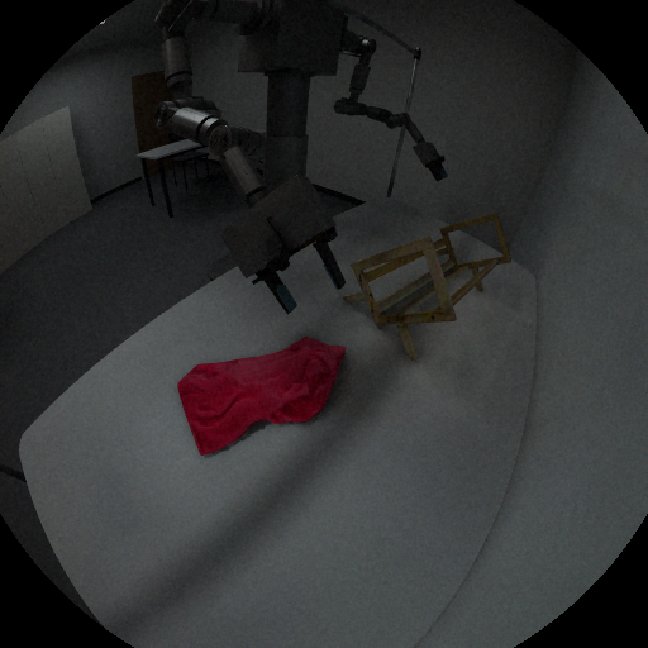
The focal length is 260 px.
Query: dist the towel at column 311, row 379 to the wooden rack at column 411, row 248? Answer in mm. Format: JSON
Result: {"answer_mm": 270}
Query: How far would I have to move to get from the spot at pixel column 360, row 256 to the spot at pixel column 105, row 420 in a straight line? Answer in mm. Format: JSON
Result: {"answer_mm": 754}
Query: Where along the depth axis is the wooden rack at column 411, row 248, counting from the camera? Answer in mm. Format: JSON
Result: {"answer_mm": 392}
Query: From where this photo was taken, how far away is the towel at column 311, row 379? Answer in mm. Format: JSON
Result: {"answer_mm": 420}
